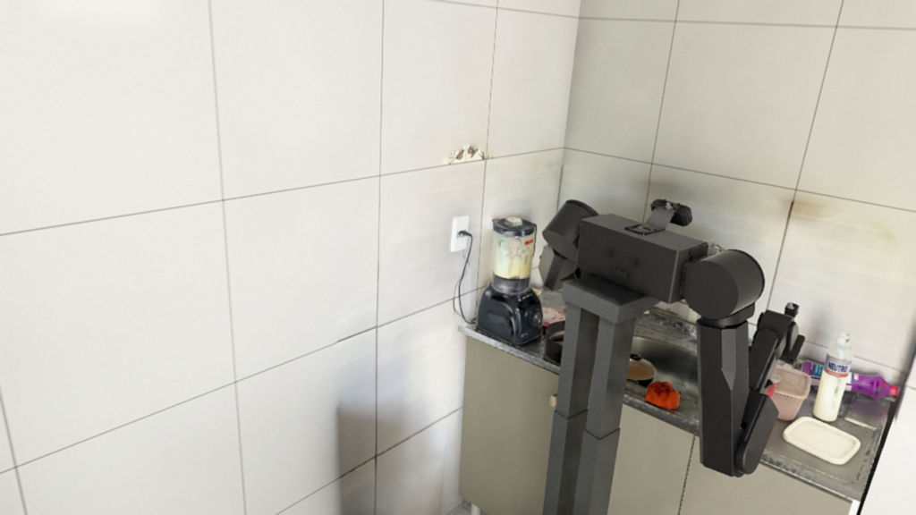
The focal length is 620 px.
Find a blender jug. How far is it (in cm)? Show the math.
Location: (507, 279)
Edge pixels: (493, 259), (533, 259)
Span in pixels = 533 - 493 = 40 px
True span ~ 12.8 cm
Depth = focal length * true span / span in pixels = 620 * 12.8 / 40 = 198.4 cm
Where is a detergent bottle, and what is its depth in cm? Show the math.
Location: (829, 395)
Edge pixels: (823, 420), (845, 331)
Span in pixels = sqrt((845 - 823)**2 + (420 - 331)**2) = 92 px
True span ~ 25.4 cm
Depth = focal length * true span / span in pixels = 620 * 25.4 / 92 = 171.2 cm
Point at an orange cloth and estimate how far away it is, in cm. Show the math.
Location: (661, 394)
Edge pixels: (646, 388), (679, 398)
Span in pixels = sqrt((679 - 646)**2 + (398 - 388)**2) = 34 px
True span ~ 9.1 cm
Depth = focal length * true span / span in pixels = 620 * 9.1 / 34 = 165.9 cm
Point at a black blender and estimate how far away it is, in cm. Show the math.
Location: (513, 316)
Edge pixels: (477, 309), (542, 318)
Span in pixels = sqrt((542 - 477)**2 + (318 - 309)**2) = 66 px
True span ~ 22.2 cm
Depth = focal length * true span / span in pixels = 620 * 22.2 / 66 = 208.5 cm
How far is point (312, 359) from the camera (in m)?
1.684
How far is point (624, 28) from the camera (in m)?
2.087
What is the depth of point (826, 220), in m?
1.813
